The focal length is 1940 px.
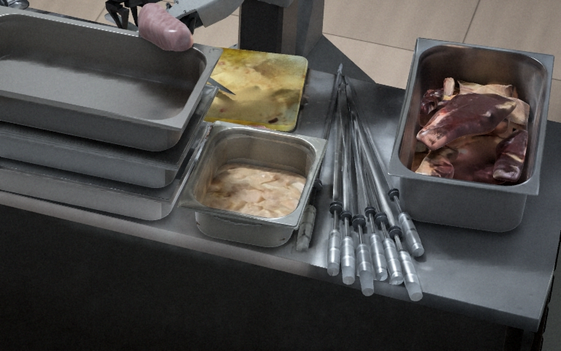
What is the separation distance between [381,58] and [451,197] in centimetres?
201.4

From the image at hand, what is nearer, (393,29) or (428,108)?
(428,108)

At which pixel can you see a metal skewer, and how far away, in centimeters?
(408, 277), 409.8 centimeters

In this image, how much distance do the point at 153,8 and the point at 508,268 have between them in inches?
37.87

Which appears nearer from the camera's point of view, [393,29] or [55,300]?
[55,300]

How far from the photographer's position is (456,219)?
424.9 centimetres

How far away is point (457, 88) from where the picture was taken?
459.7 cm

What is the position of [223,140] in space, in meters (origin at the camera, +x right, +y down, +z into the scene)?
(-0.127, -0.079, 4.353)

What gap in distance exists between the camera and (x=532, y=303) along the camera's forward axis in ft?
13.414

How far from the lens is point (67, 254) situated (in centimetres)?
502.2

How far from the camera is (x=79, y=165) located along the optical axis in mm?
4188

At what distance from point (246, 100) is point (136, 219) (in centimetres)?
49.3

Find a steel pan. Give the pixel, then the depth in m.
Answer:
[44,53], 4.369 m

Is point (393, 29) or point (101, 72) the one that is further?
point (393, 29)

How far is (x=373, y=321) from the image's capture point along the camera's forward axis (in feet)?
15.997

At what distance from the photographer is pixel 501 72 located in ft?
15.018

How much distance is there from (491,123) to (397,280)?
1.630 feet

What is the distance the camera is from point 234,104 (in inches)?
180.00

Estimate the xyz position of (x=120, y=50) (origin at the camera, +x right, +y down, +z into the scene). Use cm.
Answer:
(-35.4, -27.6, 431.3)
